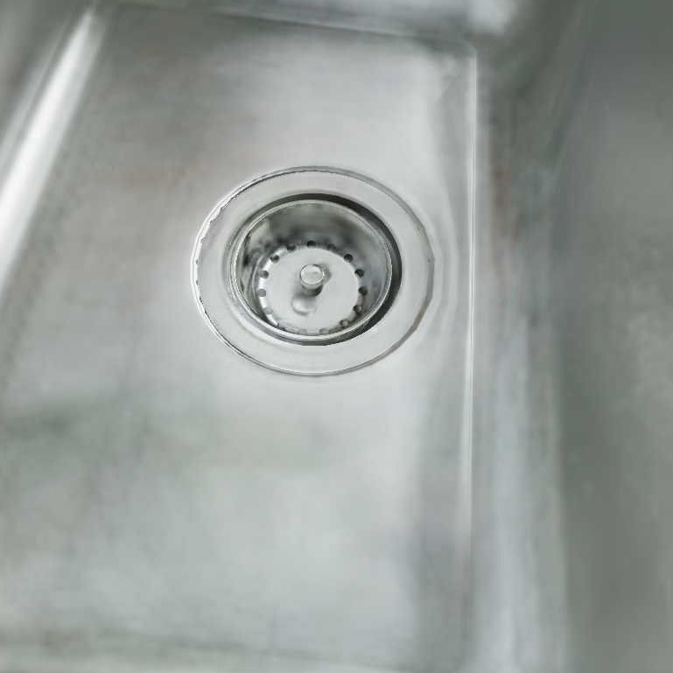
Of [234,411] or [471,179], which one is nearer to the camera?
[234,411]

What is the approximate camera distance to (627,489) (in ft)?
0.586

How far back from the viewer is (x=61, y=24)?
33.3 centimetres

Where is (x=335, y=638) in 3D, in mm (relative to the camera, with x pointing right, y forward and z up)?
(0, 225, -111)

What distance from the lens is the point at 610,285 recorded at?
8.05 inches

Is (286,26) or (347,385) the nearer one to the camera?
(347,385)

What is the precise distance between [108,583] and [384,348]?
0.145 m

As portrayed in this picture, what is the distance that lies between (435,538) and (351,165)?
0.189m

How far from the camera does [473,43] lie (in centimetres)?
35.4

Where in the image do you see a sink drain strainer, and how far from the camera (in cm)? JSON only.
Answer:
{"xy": [345, 259], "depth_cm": 32.4}

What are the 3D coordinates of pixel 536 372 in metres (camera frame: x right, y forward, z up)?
(0.086, 0.255, -0.015)

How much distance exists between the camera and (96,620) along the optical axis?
0.226 m

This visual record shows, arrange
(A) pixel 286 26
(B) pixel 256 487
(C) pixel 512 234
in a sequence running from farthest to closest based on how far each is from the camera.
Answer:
(A) pixel 286 26 > (C) pixel 512 234 > (B) pixel 256 487

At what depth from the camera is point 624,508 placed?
180 mm

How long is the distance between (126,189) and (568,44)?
8.95 inches

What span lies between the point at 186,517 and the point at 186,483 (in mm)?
13

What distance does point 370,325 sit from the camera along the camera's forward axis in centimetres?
28.9

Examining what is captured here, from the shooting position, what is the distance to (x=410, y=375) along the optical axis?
0.268 metres
